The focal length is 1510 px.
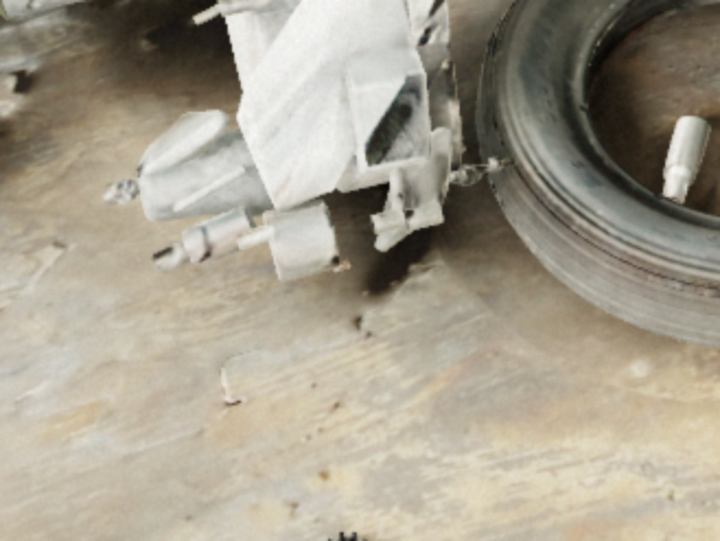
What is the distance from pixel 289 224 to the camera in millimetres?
986

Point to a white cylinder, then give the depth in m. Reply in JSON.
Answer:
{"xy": [677, 178], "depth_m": 1.095}

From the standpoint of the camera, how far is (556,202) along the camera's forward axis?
3.356 ft

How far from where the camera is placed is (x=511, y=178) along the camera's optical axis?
105.7cm

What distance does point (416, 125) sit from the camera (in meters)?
0.981

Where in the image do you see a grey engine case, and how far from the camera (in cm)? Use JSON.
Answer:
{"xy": [338, 79], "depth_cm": 96.8}

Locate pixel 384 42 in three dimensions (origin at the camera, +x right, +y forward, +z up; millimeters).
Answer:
(16, 967, 147)

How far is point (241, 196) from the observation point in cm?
102.8

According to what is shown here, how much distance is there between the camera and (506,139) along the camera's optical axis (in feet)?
3.488

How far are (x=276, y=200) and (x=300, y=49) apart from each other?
3.96 inches

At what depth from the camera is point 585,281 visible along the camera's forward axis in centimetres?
102.3

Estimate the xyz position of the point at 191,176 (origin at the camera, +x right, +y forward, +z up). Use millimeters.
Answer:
(-113, 1026, 64)

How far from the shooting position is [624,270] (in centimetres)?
99.7
